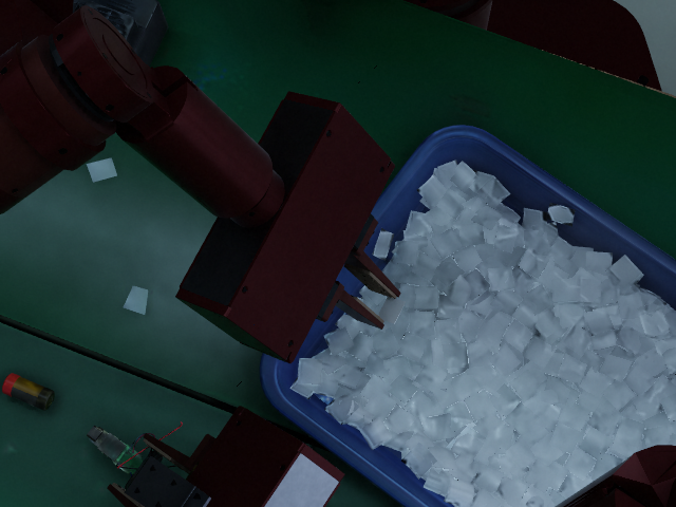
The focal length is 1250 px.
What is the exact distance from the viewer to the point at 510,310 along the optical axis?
35.19 inches

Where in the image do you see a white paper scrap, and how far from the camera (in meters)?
[134,303], 0.920 meters

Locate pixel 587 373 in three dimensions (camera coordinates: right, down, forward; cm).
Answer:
(17.6, 8.4, 88.2)

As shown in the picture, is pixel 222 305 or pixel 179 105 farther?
pixel 222 305

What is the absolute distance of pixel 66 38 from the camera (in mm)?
592

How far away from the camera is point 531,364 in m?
0.887

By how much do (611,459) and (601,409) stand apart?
0.035 meters

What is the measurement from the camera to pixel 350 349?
35.26 inches

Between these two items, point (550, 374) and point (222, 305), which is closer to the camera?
point (222, 305)

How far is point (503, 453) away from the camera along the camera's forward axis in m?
0.872

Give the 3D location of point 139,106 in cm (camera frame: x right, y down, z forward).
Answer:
(-9.6, -7.2, 60.9)

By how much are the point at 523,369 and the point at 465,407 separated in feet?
0.163

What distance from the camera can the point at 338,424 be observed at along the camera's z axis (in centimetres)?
88.3

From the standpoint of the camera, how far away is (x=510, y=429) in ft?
2.878

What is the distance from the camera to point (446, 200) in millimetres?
915

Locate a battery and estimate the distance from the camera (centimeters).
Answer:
[37,394], 89.1 centimeters

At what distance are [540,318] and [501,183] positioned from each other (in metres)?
0.106

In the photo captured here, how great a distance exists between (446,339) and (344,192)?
0.608ft

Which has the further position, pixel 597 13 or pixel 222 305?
pixel 597 13
